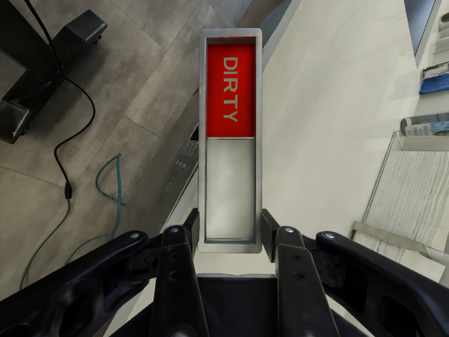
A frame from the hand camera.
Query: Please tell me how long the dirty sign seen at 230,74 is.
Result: 17.6 cm
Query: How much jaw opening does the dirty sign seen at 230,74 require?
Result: 4.9 cm
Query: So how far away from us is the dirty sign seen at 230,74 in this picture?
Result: 12.7 cm
